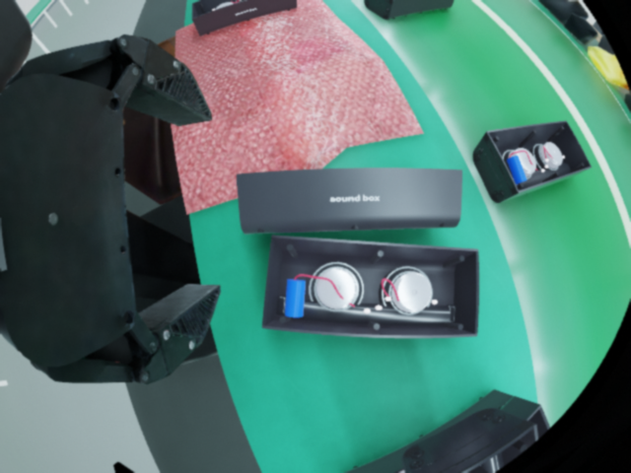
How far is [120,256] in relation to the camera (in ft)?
0.227

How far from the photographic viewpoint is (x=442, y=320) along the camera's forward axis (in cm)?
27.7

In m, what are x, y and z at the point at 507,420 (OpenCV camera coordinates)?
(0.137, 0.131, 0.129)

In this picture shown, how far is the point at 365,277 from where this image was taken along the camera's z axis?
1.024 ft

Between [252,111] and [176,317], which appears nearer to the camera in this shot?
[176,317]

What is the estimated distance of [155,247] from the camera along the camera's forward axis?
57.0 centimetres

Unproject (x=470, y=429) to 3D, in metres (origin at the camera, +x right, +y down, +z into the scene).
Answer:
(0.116, 0.143, 0.144)

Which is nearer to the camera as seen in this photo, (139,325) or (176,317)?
(139,325)

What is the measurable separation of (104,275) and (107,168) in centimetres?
3.2

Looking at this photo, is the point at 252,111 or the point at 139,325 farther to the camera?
the point at 252,111

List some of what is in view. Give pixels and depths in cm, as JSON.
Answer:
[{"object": "black speaker housing", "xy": [439, 201], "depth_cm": 24.5}]

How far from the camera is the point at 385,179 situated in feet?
0.792

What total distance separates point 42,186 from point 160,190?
121.9 cm

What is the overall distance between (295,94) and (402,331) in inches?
13.40

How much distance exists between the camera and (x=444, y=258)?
291 millimetres

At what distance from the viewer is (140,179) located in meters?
0.938

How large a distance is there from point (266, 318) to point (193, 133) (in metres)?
0.283

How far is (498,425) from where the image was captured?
0.425 ft
